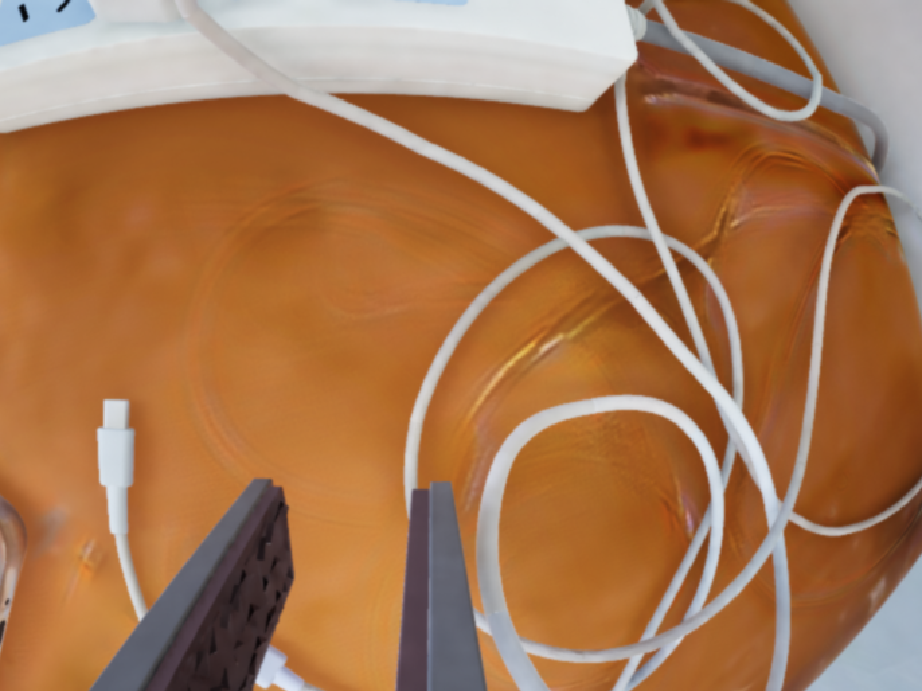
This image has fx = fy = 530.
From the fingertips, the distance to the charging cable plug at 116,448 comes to 7 centimetres.
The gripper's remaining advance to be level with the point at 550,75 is 6 centimetres.
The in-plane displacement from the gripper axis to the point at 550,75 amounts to 4 centimetres to the right and 10 centimetres up.
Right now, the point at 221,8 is 12 centimetres from the gripper tips.
